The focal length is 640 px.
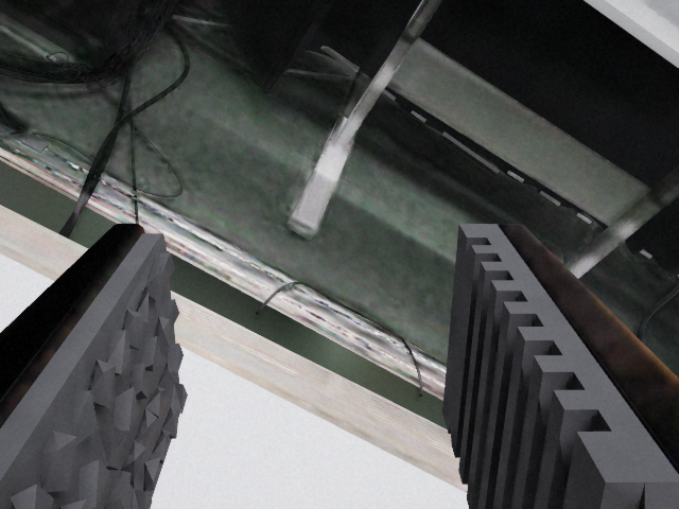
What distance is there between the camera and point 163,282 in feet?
0.214

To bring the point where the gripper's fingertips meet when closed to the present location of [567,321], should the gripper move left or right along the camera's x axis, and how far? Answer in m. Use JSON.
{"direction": "right", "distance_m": 0.019}

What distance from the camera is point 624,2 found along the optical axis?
1207 mm

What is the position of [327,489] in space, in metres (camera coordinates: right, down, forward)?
(-0.007, 0.128, 0.349)

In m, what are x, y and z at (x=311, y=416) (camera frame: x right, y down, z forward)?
(-0.016, 0.095, 0.374)

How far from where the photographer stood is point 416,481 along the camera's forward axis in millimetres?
382

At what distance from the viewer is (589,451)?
3.4 centimetres

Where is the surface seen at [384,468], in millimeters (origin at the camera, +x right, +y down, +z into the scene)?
(27, 126, 377)

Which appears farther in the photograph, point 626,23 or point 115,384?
point 626,23

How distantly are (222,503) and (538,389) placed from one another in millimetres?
303

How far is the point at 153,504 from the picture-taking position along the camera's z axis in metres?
0.298

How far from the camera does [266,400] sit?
0.366 metres

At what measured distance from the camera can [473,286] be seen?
0.061 metres

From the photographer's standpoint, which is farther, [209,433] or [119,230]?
[209,433]

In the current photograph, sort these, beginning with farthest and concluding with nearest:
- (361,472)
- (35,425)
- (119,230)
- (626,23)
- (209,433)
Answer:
(626,23)
(361,472)
(209,433)
(119,230)
(35,425)

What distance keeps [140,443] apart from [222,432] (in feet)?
0.970

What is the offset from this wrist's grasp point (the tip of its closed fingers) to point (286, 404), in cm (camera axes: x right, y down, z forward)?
(-2.8, 7.9, 29.9)

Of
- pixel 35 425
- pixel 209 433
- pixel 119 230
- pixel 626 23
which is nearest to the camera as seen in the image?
pixel 35 425

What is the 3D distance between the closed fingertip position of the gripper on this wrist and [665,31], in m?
1.395

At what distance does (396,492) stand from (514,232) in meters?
0.336

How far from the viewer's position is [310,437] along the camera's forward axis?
1.196 ft

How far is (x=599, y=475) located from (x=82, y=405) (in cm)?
3.2

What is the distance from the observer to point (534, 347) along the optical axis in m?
0.045

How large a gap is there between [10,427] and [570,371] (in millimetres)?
34

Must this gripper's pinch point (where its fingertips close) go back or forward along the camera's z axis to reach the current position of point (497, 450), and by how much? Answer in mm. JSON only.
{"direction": "back", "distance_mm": 18}

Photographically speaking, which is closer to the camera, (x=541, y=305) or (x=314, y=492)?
(x=541, y=305)

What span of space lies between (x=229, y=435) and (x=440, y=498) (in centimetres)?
13.6
